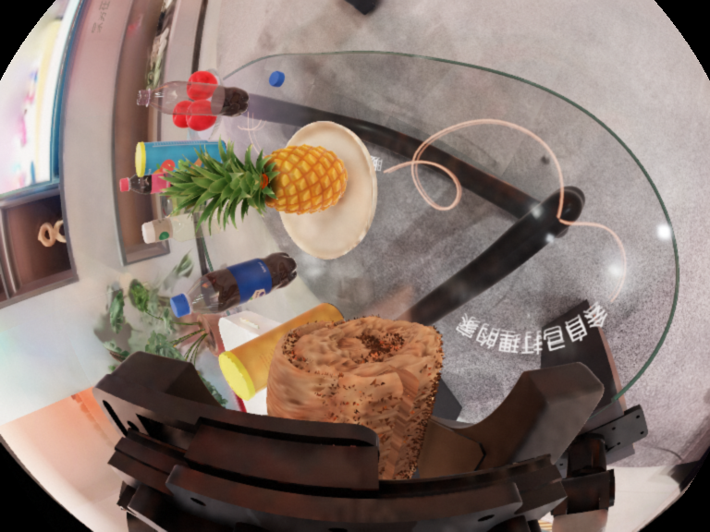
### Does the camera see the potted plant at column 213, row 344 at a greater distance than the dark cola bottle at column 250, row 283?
yes

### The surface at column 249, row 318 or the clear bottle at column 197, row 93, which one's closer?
the clear bottle at column 197, row 93

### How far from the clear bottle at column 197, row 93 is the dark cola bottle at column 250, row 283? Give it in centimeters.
34.4 cm

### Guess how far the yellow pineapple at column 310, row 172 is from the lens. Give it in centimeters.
29.5 cm

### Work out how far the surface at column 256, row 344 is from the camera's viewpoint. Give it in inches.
13.2 in

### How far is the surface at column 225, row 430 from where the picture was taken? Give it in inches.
1.4 in

